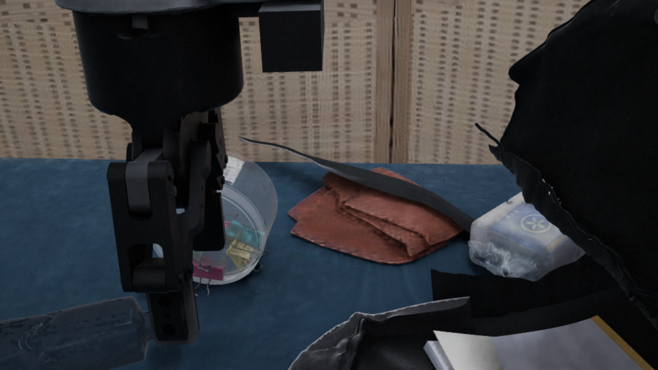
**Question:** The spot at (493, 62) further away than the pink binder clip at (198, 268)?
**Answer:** yes

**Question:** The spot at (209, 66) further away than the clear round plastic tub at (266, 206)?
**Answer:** no

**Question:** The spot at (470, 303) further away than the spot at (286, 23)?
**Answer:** yes

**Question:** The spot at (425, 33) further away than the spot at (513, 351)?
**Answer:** yes

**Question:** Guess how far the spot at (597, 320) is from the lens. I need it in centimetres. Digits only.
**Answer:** 52.3

